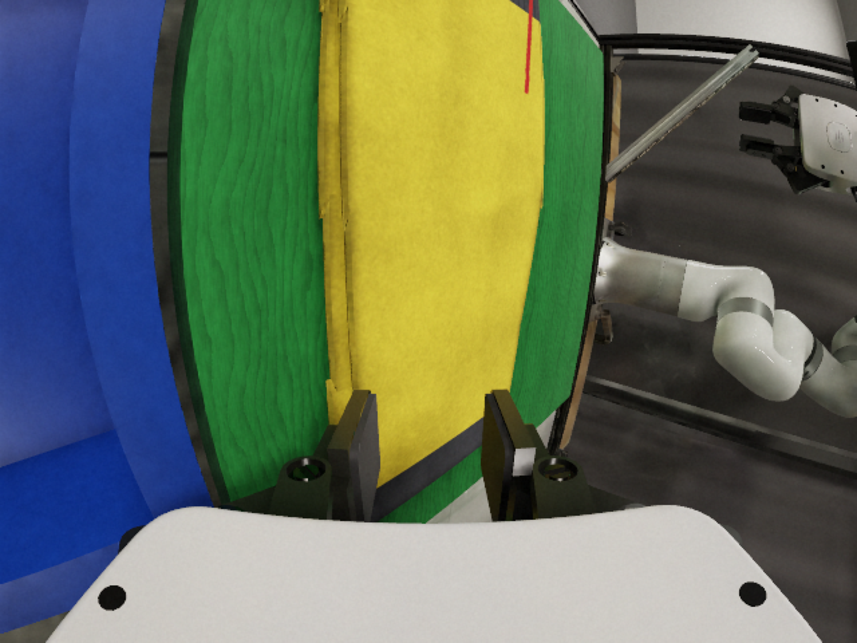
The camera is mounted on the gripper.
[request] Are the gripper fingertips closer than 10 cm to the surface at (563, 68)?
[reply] No.
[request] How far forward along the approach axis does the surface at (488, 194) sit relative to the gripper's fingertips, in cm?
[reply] 7.3 cm.
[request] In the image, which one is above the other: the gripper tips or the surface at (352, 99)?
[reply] The surface at (352, 99).
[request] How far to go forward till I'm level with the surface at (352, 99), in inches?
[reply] 0.3 in.
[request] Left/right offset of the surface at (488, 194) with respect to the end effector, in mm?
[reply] Right by 28 mm.
